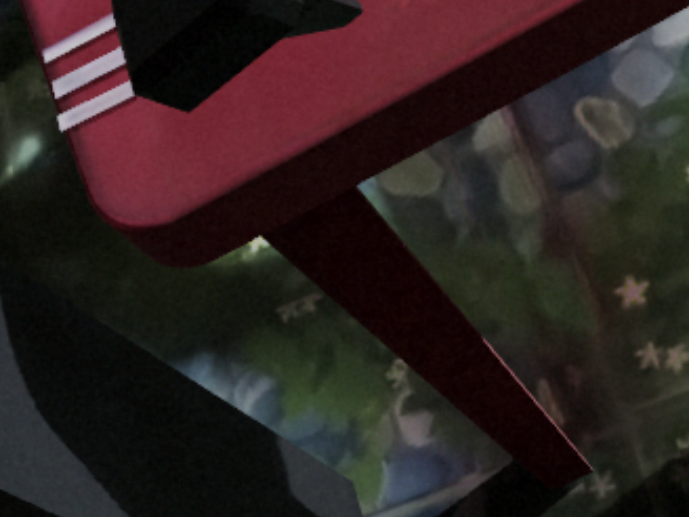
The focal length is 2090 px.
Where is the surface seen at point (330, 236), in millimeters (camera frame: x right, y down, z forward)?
(-7, -11, 1020)

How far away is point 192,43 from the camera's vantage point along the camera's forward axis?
2.131 ft

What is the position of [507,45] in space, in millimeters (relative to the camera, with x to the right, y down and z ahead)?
(71, -93, 909)

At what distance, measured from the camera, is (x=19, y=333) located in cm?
102.6

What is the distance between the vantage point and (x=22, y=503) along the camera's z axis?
37.70 inches

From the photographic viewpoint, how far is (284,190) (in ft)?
3.121

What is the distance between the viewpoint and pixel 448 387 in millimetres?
1194

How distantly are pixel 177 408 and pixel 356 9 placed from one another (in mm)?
487

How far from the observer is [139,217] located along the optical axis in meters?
0.951

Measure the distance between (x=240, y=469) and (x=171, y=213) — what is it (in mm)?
321

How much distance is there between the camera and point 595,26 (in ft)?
3.013

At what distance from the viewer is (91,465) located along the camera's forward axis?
3.409 ft

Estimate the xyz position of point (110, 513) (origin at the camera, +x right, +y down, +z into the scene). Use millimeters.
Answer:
(-116, 126, 1036)

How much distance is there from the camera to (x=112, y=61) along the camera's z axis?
0.985 metres
